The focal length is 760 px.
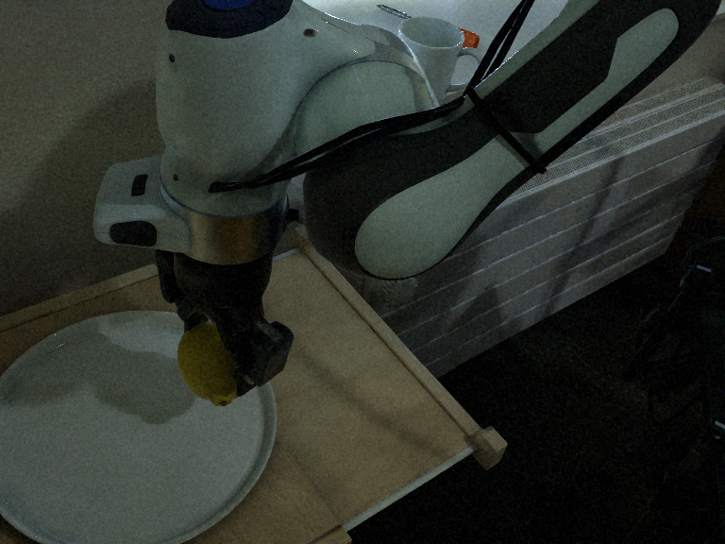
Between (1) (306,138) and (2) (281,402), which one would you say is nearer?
(1) (306,138)

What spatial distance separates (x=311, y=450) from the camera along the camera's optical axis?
0.764 meters

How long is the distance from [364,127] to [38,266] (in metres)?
0.633

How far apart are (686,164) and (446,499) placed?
862 mm

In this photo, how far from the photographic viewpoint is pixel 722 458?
773 mm

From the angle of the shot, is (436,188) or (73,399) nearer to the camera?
(436,188)

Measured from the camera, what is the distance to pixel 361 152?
1.323 feet

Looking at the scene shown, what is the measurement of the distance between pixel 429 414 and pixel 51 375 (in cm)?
38.5

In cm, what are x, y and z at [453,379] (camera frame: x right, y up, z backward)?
(20.8, -24.4, -172.7)

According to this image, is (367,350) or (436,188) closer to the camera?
(436,188)

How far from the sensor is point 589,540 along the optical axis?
1412 mm

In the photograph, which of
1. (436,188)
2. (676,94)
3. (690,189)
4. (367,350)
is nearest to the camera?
(436,188)

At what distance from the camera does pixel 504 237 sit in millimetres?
1309

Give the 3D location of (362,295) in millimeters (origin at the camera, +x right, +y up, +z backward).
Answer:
(-1, -35, -1140)

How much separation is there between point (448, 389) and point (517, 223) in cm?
53.4

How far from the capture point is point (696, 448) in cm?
77.5

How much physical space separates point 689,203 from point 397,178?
156.8 cm

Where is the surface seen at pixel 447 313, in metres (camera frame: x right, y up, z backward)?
(0.153, -0.074, -1.360)

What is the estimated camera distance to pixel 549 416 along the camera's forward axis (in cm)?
169.0

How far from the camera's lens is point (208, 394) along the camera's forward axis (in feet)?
2.123

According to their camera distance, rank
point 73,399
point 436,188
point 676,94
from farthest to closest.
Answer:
point 676,94
point 73,399
point 436,188

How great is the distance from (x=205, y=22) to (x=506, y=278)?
1080 millimetres

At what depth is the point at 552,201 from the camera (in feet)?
4.376
